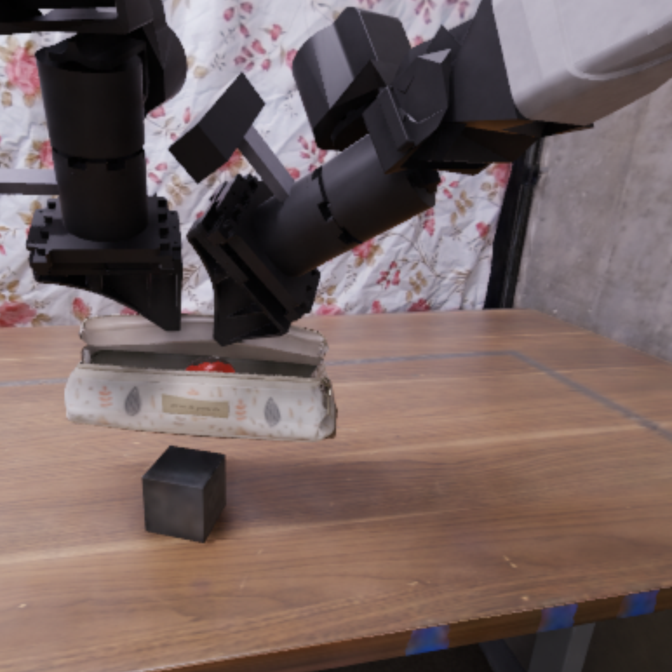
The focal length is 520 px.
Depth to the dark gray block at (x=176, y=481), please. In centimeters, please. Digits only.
39.3
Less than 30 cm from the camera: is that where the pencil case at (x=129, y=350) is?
no
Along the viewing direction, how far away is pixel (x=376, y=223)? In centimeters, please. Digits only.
32.1
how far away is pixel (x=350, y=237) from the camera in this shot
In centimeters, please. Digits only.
33.6
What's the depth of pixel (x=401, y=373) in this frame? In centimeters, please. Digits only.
79.1
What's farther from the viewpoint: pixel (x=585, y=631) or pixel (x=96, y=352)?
pixel (x=585, y=631)
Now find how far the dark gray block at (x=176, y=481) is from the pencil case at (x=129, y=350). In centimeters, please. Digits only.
12.7
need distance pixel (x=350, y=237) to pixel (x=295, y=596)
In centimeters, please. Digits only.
25.2
